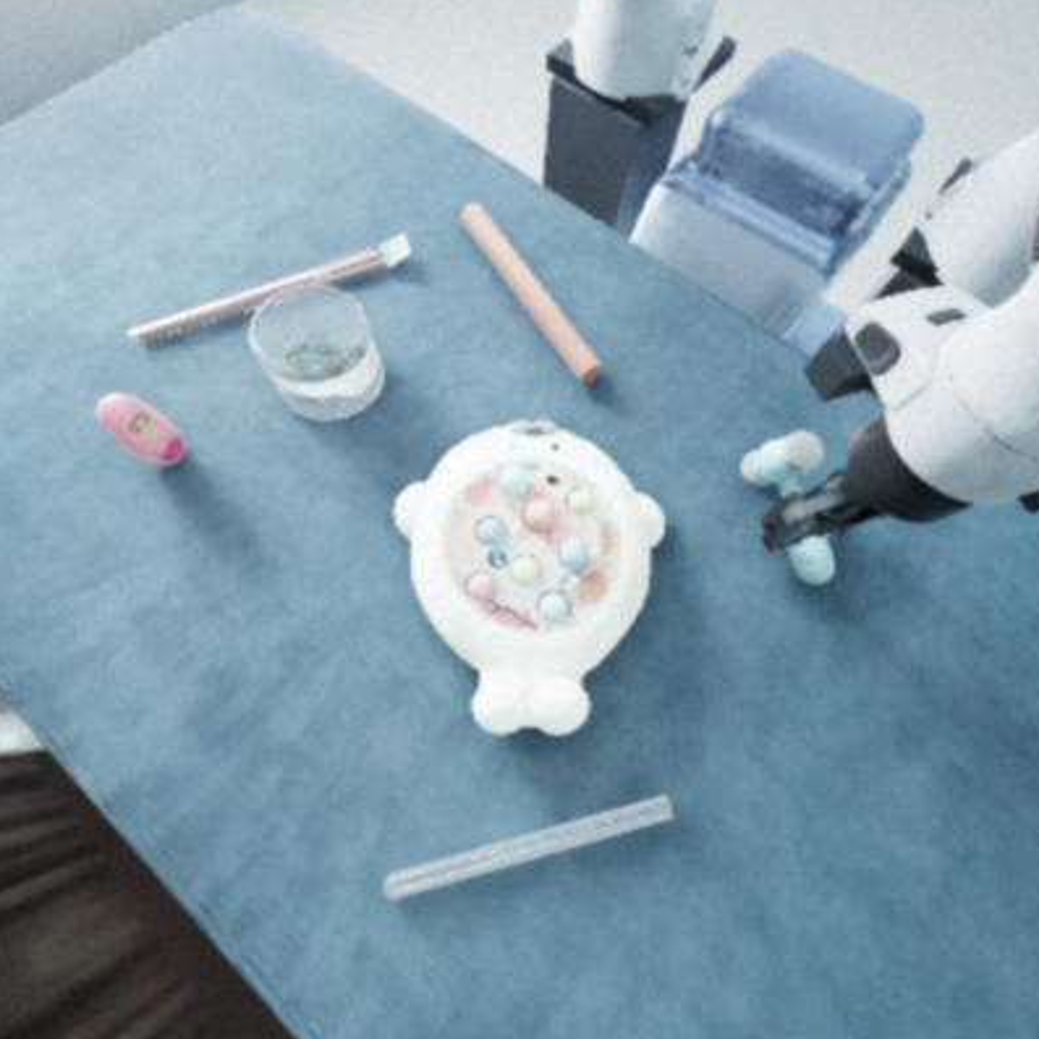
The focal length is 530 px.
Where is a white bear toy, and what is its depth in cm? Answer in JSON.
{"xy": [514, 571], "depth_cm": 39.3}
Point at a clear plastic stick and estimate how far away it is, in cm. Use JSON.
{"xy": [477, 859], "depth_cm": 35.8}
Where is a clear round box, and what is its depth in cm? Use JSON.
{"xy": [336, 359], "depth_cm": 43.4}
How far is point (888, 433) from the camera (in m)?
0.30
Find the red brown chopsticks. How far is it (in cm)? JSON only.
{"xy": [336, 276], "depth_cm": 53.7}
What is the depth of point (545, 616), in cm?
38.4
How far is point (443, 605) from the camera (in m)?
0.39
